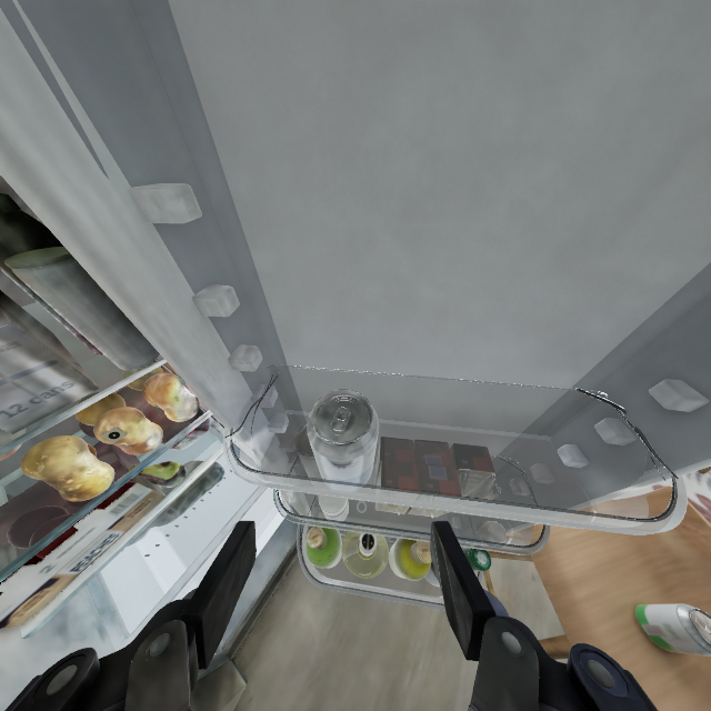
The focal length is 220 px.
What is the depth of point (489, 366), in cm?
24.4
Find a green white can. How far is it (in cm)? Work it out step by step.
Position in the image: (684, 620)
Opposite edges: (673, 604), (673, 652)
Span in pixels = 652 - 604 = 48 px
Real span ≈ 9.5 cm
Depth = focal length * real span / span in pixels = 220 * 9.5 / 48 = 43.5 cm
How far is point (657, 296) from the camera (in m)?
0.17
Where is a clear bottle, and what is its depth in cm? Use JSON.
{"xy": [371, 548], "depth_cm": 34.1}
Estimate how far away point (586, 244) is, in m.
0.15
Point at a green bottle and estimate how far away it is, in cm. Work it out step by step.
Position in the image: (321, 551)
Opposite edges: (305, 547), (341, 547)
Span in pixels = 341 - 305 = 36 px
Real span ≈ 6.9 cm
Depth = focal length * real span / span in pixels = 220 * 6.9 / 36 = 42.2 cm
